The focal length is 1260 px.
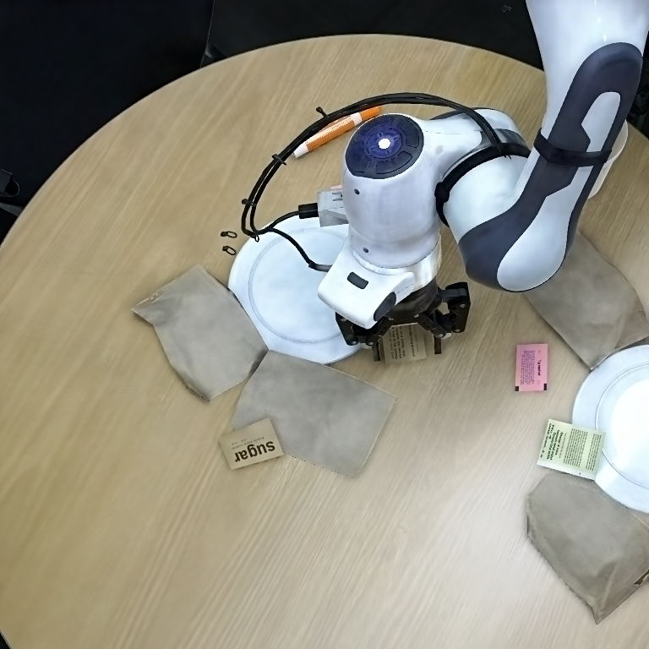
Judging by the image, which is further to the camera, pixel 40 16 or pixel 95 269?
pixel 40 16

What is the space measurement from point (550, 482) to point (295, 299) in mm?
348

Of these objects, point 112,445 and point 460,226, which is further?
point 112,445

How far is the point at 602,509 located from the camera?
4.362 feet

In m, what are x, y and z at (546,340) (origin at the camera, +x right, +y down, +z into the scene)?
(0.246, 0.017, 1.401)

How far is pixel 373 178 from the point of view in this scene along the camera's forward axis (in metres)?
1.095

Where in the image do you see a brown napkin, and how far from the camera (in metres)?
[346,422], 1.385 metres

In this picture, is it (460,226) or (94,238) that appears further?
(94,238)

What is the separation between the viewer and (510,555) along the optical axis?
4.339ft

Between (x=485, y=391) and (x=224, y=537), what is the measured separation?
0.324 m

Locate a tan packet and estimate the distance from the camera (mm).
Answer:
(263, 437), 1383 mm

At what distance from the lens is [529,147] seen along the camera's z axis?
1485mm

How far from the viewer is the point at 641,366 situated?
1.373 meters

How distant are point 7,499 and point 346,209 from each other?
52.6 cm

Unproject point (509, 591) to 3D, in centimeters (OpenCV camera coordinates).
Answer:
(19.2, 27.7, 131.0)

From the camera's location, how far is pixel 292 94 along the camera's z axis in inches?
60.47

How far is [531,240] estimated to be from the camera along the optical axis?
42.49 inches

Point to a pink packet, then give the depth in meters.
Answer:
(534, 358), 1.390 meters

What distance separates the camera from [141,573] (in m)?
1.347

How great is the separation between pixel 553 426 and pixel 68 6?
1.037 m

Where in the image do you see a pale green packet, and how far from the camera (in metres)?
(568, 439), 1.353 metres
